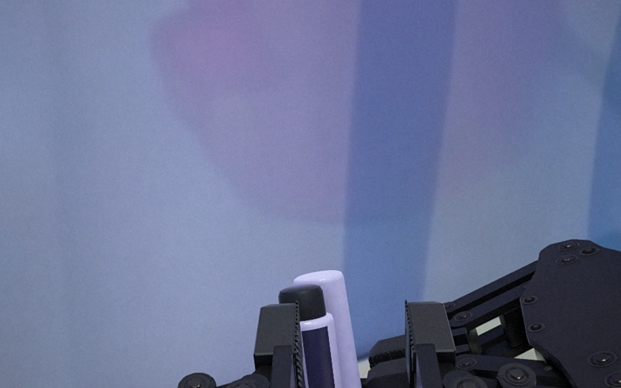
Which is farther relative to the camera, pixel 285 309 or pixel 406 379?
pixel 406 379

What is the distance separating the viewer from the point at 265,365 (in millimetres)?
161

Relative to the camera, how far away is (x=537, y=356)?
0.204 metres

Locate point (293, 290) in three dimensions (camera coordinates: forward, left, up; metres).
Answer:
(0.198, 0.004, -0.025)

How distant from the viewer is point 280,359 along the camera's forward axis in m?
0.157

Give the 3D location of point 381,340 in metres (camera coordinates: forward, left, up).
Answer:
(0.237, -0.022, -0.046)

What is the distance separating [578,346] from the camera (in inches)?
7.57

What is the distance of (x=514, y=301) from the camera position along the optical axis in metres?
0.233

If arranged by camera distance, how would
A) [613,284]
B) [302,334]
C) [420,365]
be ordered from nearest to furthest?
[420,365] < [302,334] < [613,284]

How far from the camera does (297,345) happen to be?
0.166 metres

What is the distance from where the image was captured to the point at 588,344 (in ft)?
0.628

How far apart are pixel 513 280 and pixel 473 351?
0.030 m

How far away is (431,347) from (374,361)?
0.247 ft

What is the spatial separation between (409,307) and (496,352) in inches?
3.11

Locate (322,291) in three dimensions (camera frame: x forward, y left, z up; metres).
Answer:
(0.202, -0.003, -0.026)

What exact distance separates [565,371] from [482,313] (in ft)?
0.157

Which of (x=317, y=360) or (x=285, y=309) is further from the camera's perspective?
(x=317, y=360)

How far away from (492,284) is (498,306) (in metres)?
0.016

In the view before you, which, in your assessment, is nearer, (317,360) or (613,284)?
(317,360)

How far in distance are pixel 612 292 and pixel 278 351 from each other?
10.5 centimetres

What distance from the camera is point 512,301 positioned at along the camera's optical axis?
0.232 meters

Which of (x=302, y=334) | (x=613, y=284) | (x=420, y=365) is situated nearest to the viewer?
(x=420, y=365)

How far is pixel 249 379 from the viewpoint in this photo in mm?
153
